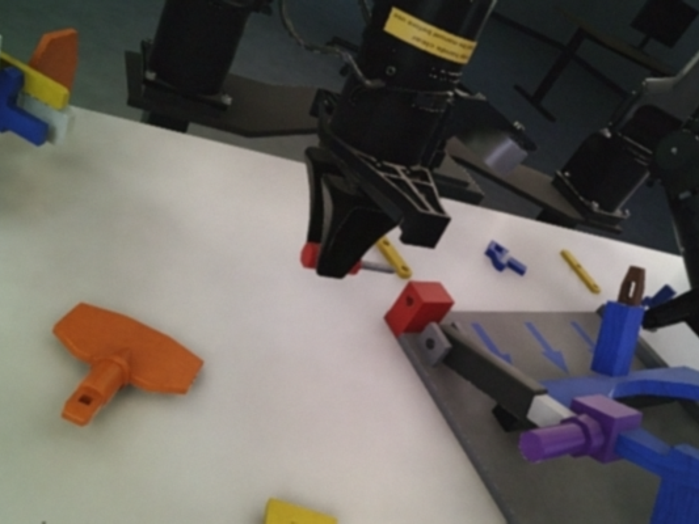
distance camera the blade seen at (161,370) -> about 0.313 m
distance camera the lever seen at (493,249) -> about 0.622 m
distance camera the link seen at (582,274) -> about 0.687 m
distance camera the purple rod seen at (531,440) -> about 0.318 m
